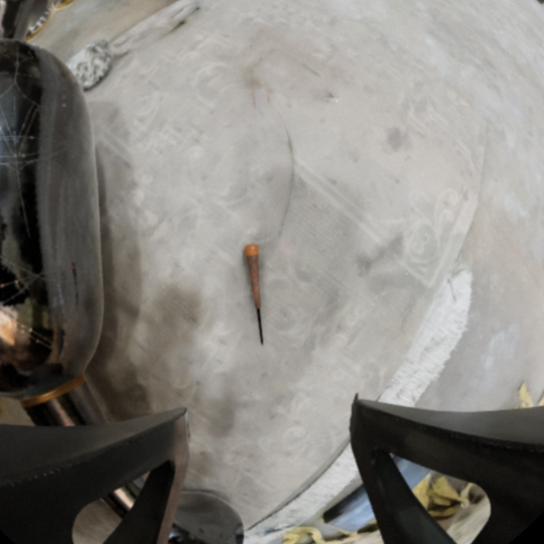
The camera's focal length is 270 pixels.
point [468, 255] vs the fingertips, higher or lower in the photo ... Higher.
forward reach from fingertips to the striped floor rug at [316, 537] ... 179 mm.
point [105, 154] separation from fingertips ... 324 mm.
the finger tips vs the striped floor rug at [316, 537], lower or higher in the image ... Higher.
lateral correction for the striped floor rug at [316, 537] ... Right: 78 mm.
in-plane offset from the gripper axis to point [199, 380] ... Left: 67 mm, down: 78 mm.
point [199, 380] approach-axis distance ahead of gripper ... 190 mm.
